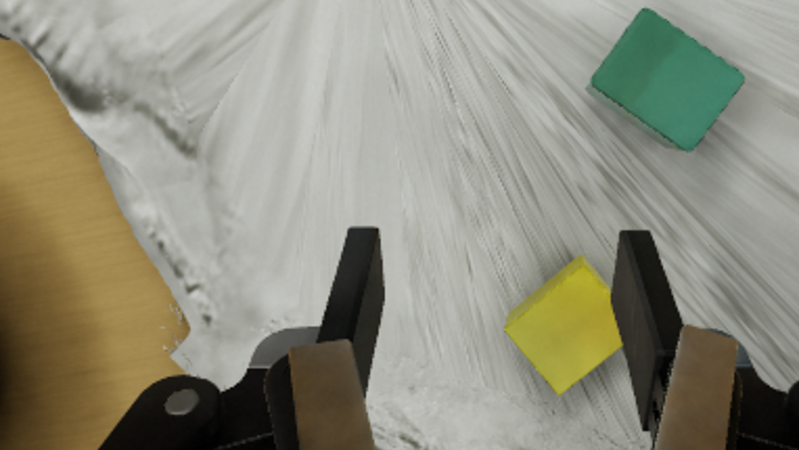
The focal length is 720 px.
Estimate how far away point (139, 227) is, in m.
0.277
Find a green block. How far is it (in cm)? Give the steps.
Position in the image: (657, 70)
Edge pixels: (613, 46), (716, 119)
Size in the image = √((716 - 613)² + (119 - 46)²) = 126 px
Physical size ≈ 3.7 cm
Distance from the camera = focal length · physical size / size in the image = 720 · 3.7 / 126 = 21.1 cm
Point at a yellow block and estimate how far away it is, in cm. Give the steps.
Position in the image: (576, 323)
Edge pixels: (539, 287), (600, 361)
Size in the image = √((600 - 539)² + (361 - 287)²) = 96 px
Physical size ≈ 3.2 cm
Distance from the camera = focal length · physical size / size in the image = 720 · 3.2 / 96 = 24.0 cm
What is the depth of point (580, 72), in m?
0.259
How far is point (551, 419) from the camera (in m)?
0.264
